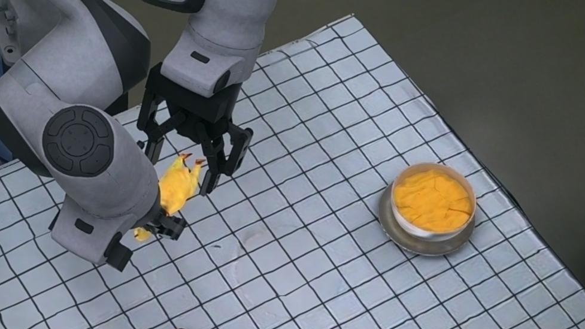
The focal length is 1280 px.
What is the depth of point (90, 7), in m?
1.273
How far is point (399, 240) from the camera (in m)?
1.747
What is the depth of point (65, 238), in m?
1.366
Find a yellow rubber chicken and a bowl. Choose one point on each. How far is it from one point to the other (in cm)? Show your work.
Yellow rubber chicken: pixel (178, 178), depth ≈ 157.5 cm
Bowl: pixel (414, 231), depth ≈ 170.6 cm
Offset across the image ≈ 31.2 cm
Depth offset = 170.6 - 157.5 = 13.1 cm
Distance = √(offset across the image² + depth offset²) = √(31.2² + 13.1²) = 33.8 cm
